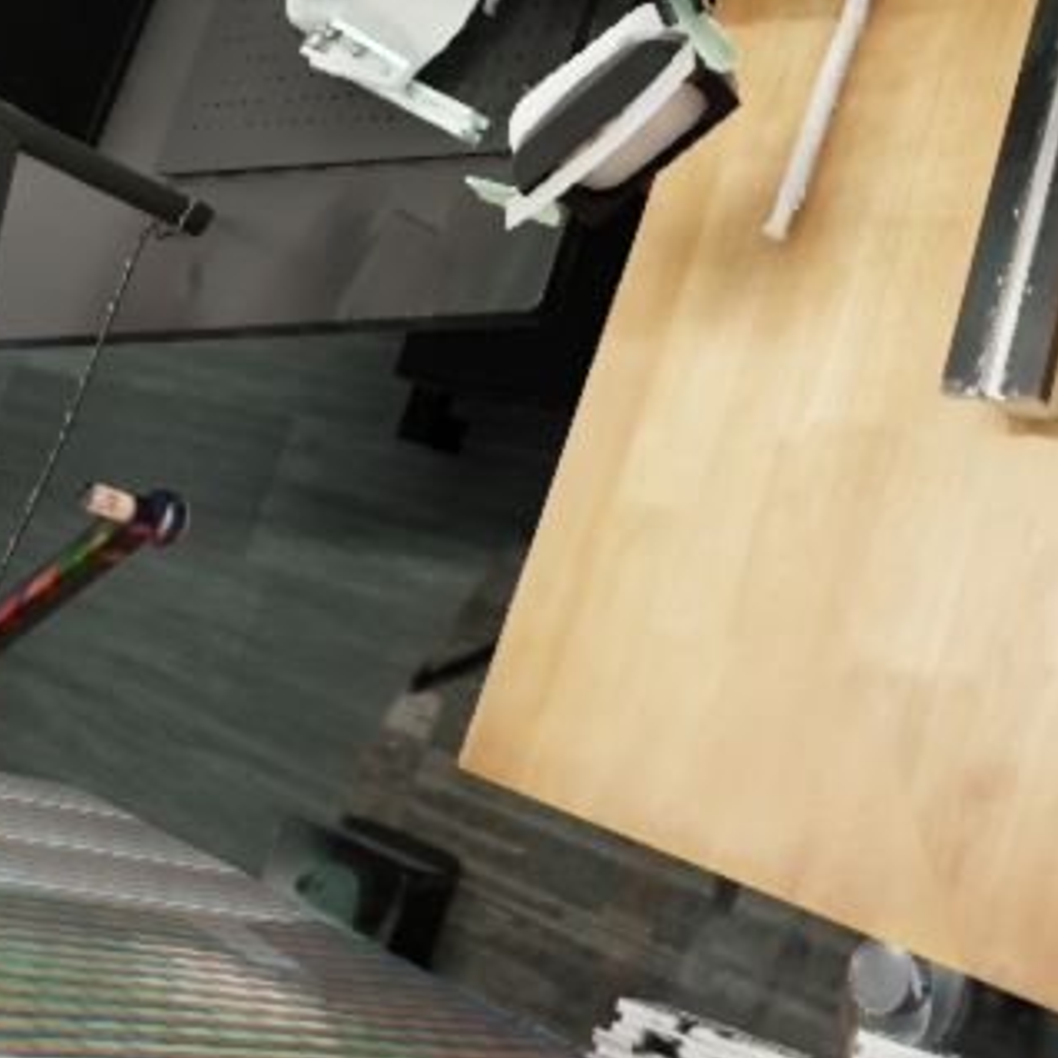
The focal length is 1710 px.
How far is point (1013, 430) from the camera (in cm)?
103.5
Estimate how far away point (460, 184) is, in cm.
147.7
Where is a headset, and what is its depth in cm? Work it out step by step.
Location: (557, 138)
Edges: (505, 205), (721, 29)
Span in pixels = √((721 − 505)² + (205 − 29)²) = 279 px
Real span ≈ 18.3 cm
Depth = focal length × real span ÷ span in pixels = 1710 × 18.3 ÷ 279 = 112.2 cm
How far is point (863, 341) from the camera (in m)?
1.133
